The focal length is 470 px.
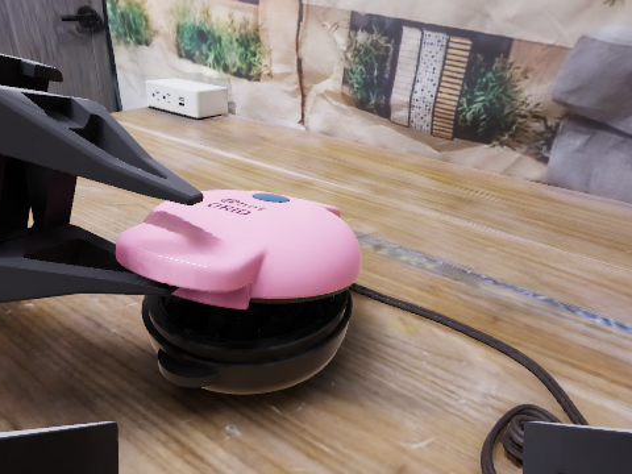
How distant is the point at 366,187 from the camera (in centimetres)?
52.8

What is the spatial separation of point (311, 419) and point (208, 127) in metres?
0.595

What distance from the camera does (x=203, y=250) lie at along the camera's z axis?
0.189m

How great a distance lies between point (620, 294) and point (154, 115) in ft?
2.345

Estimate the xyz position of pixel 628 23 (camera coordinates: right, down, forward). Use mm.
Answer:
(291, -200, 450)

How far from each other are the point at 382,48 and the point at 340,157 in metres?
0.148

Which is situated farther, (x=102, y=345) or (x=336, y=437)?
(x=102, y=345)

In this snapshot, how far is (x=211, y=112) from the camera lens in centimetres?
78.6

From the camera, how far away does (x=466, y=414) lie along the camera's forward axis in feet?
0.797

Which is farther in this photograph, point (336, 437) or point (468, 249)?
point (468, 249)

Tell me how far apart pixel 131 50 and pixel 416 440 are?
0.936 metres

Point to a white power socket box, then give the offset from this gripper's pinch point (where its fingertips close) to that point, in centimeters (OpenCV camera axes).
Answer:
[161, 96], offset (-27.2, -29.7, 68.9)

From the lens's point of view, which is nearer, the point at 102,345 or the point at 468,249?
the point at 102,345

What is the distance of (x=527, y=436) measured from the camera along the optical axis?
0.115 metres

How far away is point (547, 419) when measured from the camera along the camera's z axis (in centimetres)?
23.7

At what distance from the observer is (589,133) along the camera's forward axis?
0.523 metres

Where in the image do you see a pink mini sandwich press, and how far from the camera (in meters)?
(261,310), 0.247 meters

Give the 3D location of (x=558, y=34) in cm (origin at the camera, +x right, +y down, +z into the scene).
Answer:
(24.5, -20.4, 48.4)

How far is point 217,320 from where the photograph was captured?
0.785ft
